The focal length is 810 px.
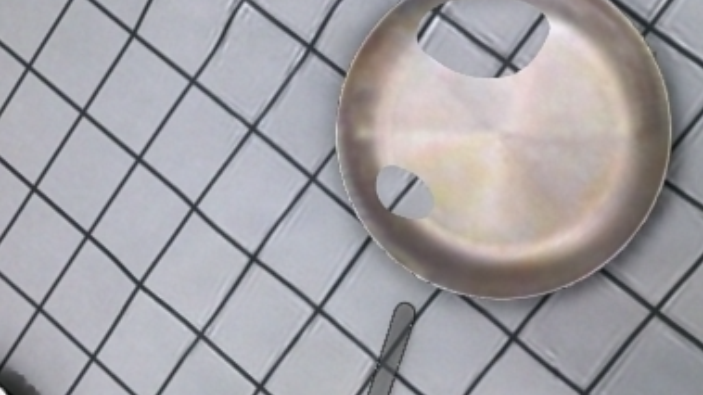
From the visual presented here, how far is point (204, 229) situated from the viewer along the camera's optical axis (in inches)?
15.21

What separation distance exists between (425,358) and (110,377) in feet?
0.527

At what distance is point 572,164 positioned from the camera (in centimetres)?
33.6

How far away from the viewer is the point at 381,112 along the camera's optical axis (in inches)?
14.12

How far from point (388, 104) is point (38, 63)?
18.2 cm

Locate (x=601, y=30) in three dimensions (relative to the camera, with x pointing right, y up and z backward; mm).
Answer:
(104, 69, -326)

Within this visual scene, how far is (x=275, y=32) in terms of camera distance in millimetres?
370

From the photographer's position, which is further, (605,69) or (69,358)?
(69,358)

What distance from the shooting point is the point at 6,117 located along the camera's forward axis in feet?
1.375

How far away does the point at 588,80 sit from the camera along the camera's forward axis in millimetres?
331

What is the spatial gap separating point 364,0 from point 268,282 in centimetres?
13.7

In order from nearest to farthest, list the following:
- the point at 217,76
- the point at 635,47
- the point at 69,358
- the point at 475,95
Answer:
the point at 635,47 < the point at 475,95 < the point at 217,76 < the point at 69,358

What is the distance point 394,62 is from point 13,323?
0.238 m

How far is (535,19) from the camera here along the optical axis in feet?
1.100

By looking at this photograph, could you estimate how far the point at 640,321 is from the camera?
33.3cm

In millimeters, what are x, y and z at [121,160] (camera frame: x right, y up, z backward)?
(-111, 18, -401)

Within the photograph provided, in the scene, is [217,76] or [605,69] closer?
[605,69]

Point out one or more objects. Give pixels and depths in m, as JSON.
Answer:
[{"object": "silver plate", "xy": [536, 154], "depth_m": 0.340}]
